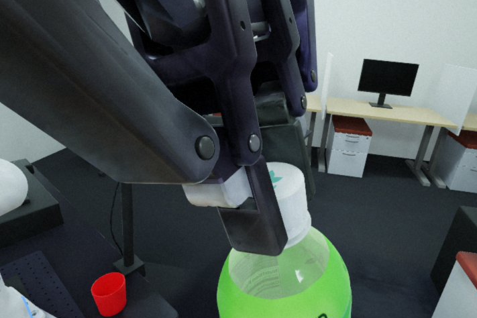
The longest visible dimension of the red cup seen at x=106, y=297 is 100 millimetres.
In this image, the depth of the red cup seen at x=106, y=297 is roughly 641 millimetres.
